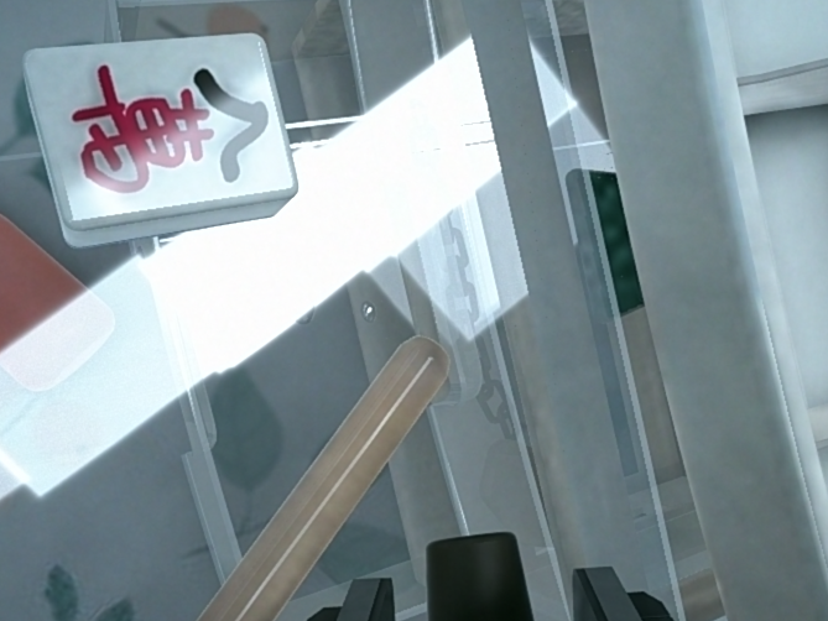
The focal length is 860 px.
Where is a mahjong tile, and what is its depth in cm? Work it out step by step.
Pixel: (113, 129)
Endpoints: (42, 151), (282, 112)
Size in pixels = √((282 − 42)² + (151 − 112)²) = 243 px
Physical size ≈ 4.3 cm
Depth = focal length × physical size ÷ size in pixels = 860 × 4.3 ÷ 243 = 15.2 cm
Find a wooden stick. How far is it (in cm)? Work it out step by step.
Pixel: (422, 372)
Endpoints: (289, 496), (337, 530)
Size in pixels = √((337 − 289)² + (530 − 496)²) = 59 px
Physical size ≈ 1.2 cm
Depth = focal length × physical size ÷ size in pixels = 860 × 1.2 ÷ 59 = 17.5 cm
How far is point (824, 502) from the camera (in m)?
0.129
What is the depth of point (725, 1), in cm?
15.5
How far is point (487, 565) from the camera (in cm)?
17.9
